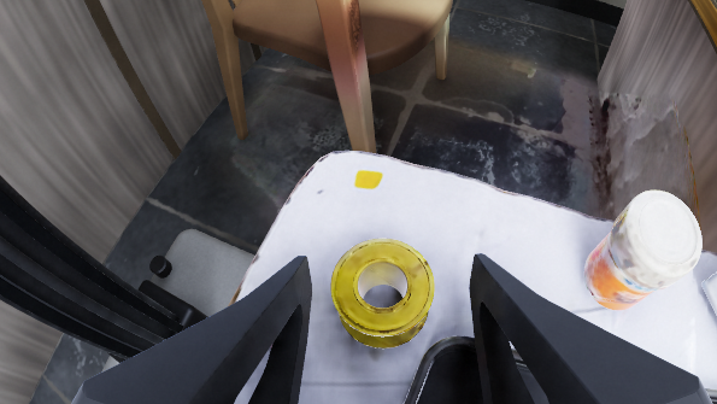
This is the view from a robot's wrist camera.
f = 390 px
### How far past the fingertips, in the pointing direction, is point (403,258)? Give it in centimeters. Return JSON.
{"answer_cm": 0.5}

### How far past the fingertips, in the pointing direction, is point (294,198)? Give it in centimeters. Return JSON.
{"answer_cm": 4.6}

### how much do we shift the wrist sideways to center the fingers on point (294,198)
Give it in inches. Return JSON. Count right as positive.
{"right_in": -1.5}

